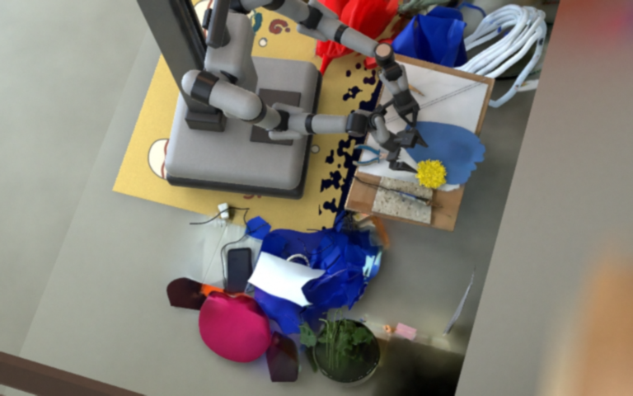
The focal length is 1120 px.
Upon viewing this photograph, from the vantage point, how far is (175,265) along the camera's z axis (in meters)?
3.907

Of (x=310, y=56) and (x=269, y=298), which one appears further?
(x=310, y=56)

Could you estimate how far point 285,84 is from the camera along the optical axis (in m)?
3.897

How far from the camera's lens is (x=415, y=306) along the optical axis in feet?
12.387

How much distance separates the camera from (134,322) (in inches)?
151.51

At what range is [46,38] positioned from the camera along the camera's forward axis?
4269 millimetres

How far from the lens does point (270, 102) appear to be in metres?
3.871

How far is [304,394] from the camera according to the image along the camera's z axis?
3.709 metres

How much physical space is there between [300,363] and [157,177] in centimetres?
85.5

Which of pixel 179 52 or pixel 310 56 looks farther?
pixel 310 56

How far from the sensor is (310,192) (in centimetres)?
394.8

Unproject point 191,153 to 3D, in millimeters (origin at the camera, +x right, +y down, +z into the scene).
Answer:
(-427, -154, 3841)

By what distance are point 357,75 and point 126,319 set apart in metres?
1.201

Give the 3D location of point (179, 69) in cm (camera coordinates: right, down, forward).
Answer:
(-42.7, -39.9, 349.1)

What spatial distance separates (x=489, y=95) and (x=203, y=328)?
122.8cm

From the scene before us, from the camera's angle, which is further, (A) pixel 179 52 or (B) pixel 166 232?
(B) pixel 166 232

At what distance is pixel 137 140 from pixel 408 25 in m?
1.061
